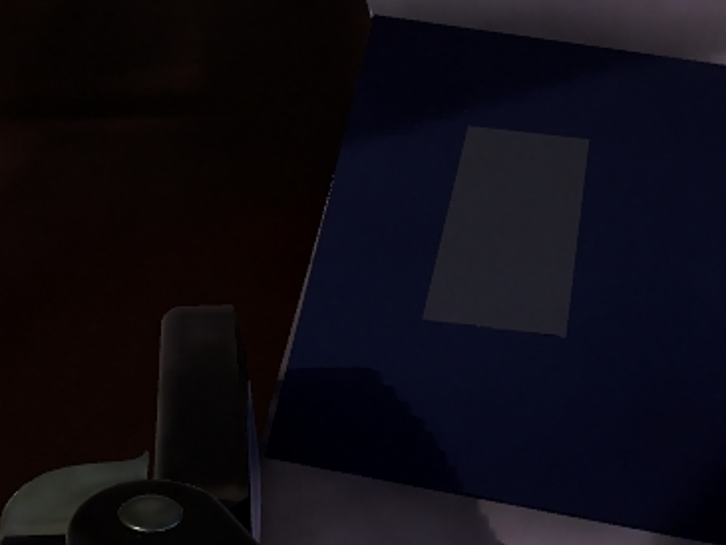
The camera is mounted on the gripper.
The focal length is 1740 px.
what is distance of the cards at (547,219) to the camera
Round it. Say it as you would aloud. Eight inches.
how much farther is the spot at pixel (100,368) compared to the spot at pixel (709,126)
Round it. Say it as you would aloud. Two inches.
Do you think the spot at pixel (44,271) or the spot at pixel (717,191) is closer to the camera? The spot at pixel (717,191).
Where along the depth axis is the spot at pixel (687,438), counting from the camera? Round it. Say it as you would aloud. Seven inches.
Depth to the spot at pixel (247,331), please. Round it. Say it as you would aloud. Eleven inches.
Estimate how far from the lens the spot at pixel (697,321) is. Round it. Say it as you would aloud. Seven inches.
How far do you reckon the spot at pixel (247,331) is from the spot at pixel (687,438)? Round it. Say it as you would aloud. Four inches.
